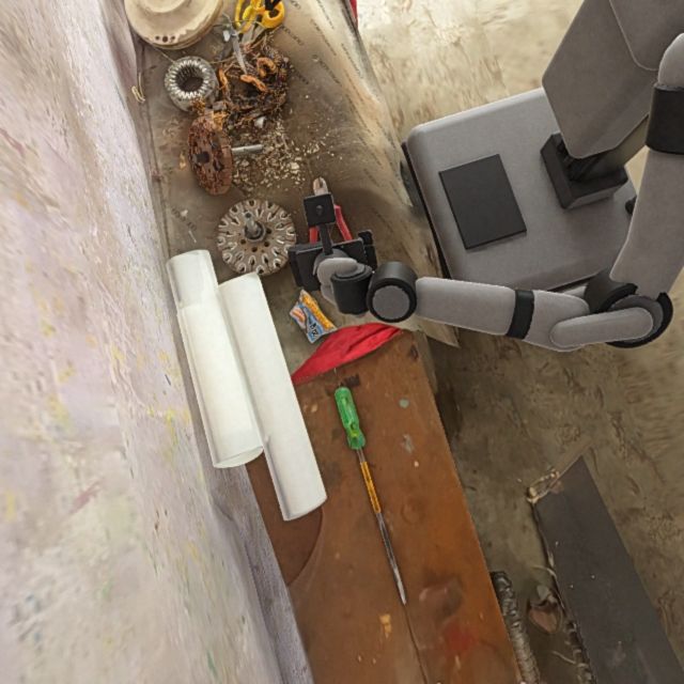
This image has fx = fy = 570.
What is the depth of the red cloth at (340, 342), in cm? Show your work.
Real size ≈ 6.1 cm
Edges: (335, 331), (349, 362)
Size in the image = √((349 - 335)² + (362 - 331)²) = 34 px
Depth = focal length · real size / size in the image = 570 · 6.1 / 34 = 102.3 cm
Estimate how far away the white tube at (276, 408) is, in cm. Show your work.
Real size ≈ 39.7 cm
Edges: (238, 277), (306, 512)
Size in the image = √((306 - 238)² + (512 - 277)²) = 245 px
Depth = focal length · real size / size in the image = 570 · 39.7 / 245 = 92.4 cm
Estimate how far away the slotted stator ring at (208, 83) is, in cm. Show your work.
Real size ≈ 9.1 cm
Edges: (169, 95), (214, 72)
Size in the image = √((214 - 169)² + (95 - 72)²) = 51 px
Depth = focal length · real size / size in the image = 570 · 9.1 / 51 = 101.7 cm
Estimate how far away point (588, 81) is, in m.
0.854
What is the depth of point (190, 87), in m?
1.083
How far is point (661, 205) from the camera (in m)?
0.606
